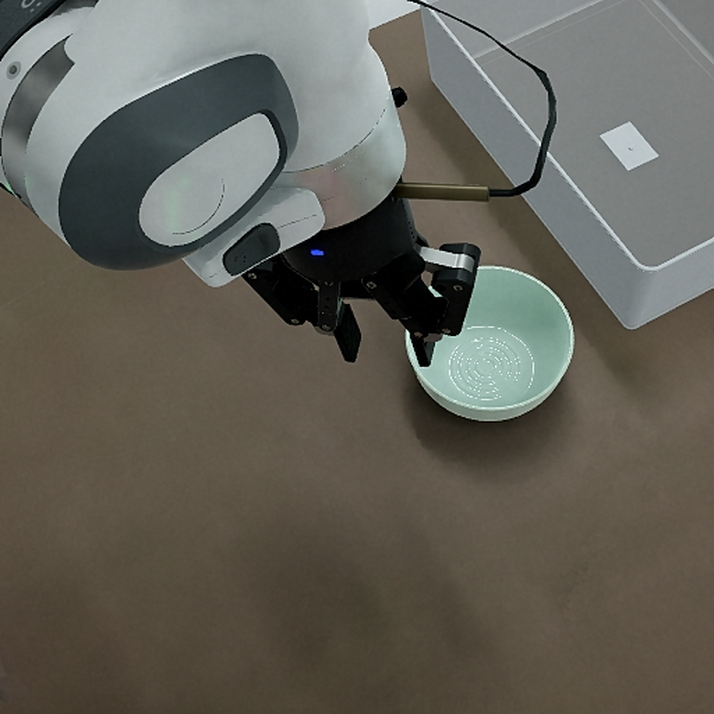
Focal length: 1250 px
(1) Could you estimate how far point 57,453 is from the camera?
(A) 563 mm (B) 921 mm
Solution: B
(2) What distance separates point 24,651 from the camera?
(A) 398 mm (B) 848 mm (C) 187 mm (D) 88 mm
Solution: B
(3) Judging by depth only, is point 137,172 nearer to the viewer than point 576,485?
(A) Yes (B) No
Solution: A
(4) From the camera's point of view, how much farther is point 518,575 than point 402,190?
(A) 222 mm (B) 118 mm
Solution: A
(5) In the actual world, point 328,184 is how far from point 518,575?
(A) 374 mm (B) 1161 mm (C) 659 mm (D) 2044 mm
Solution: A
